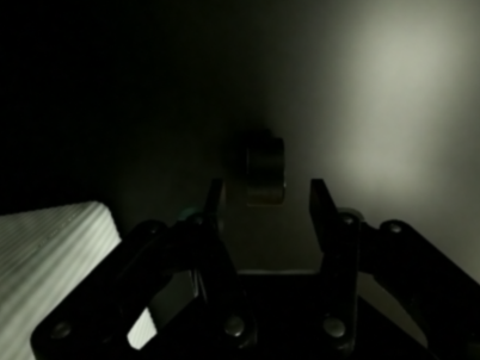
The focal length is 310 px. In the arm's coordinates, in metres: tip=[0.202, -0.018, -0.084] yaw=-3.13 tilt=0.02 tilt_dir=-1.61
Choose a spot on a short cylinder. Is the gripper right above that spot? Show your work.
Short cylinder: pixel (270, 161)
Spot straight below the gripper: (266, 179)
Gap right in the image ~ 0.002 m
Gap up in the image ~ 0.010 m
Image right, in the arm's axes = (cos(yaw), sin(yaw)) = (cos(-3.13), sin(-3.13)) = (-1.000, -0.012)
Image up, in the arm's axes = (-sin(yaw), cos(yaw)) = (0.012, -1.000)
Move = gap right * image right + gap up * image up = 0.002 * (-1.000, -0.012) + 0.010 * (0.012, -1.000) = (-0.002, -0.010) m
New position = tip + move = (0.202, -0.018) + (-0.002, -0.010) = (0.200, -0.028) m
Distance to move = sqrt((-0.002)**2 + (-0.010)**2) = 0.010 m
Lined up (within 0.02 m)? 0.010 < 0.02, so yes
